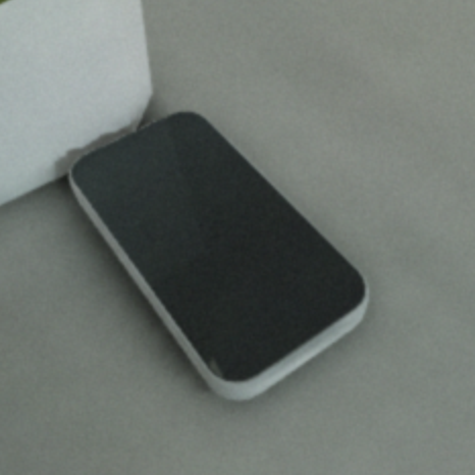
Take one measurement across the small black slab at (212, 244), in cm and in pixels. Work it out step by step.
Actual span ≈ 6.2 cm
Opposite edges: (144, 293), (283, 195)
Span in the image = √((283 − 144)² + (293 − 195)²) = 170 px
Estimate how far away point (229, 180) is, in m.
0.206
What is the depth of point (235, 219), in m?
0.195
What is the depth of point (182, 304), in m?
0.176
